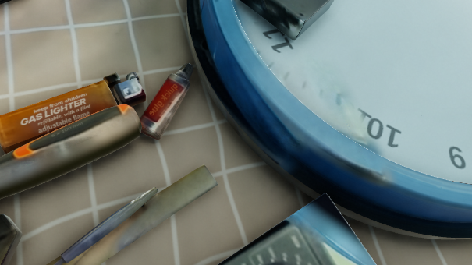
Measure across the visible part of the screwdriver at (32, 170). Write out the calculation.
True size ~ 2.4 cm
Opposite edges: (22, 145), (39, 184)
Size in the image = sqrt((39 - 22)**2 + (184 - 145)**2) = 43 px
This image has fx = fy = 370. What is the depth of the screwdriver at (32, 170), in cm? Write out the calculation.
Depth = focal length * true size / size in the image = 370 * 2.4 / 43 = 20.7 cm
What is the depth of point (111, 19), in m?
0.287
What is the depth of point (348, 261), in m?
0.204
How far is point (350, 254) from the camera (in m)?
0.206
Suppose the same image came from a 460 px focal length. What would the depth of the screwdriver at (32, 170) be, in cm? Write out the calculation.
Depth = focal length * true size / size in the image = 460 * 2.4 / 43 = 25.7 cm
